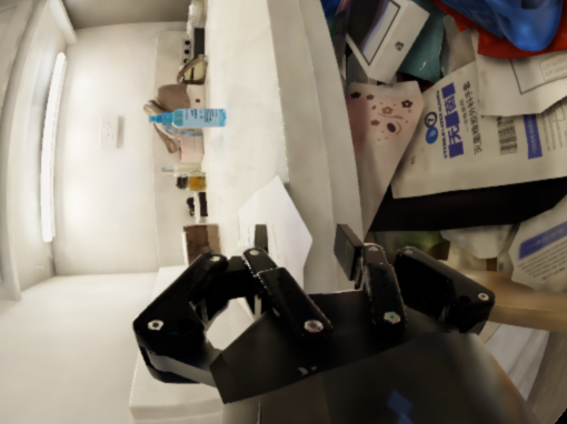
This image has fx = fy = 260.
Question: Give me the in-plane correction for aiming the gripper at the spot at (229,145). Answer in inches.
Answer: 3 to the left / 1 up

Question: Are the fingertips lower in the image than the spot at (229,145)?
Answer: yes

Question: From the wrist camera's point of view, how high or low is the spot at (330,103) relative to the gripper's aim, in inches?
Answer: 4 up

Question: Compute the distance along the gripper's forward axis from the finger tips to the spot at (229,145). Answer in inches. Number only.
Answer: 10

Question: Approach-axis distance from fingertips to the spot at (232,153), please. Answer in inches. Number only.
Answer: 9

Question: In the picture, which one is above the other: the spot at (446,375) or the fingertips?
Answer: the fingertips

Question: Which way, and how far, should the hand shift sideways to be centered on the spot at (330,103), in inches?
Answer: 2 to the right

